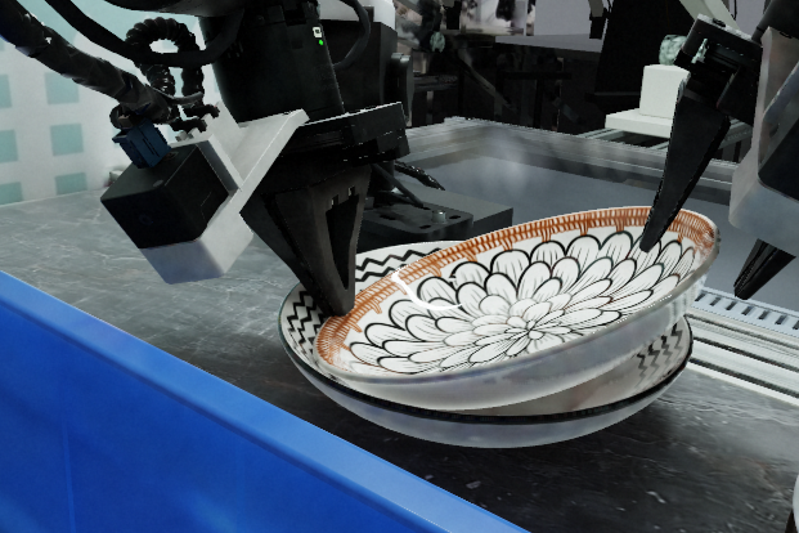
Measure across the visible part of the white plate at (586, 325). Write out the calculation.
True span ~ 17.2 cm
Edge pixels: (324, 369), (716, 257)
Span in pixels = sqrt((716 - 324)**2 + (369 - 257)**2) = 408 px
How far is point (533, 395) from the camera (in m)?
0.28
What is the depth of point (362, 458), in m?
0.15
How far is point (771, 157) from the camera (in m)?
0.21
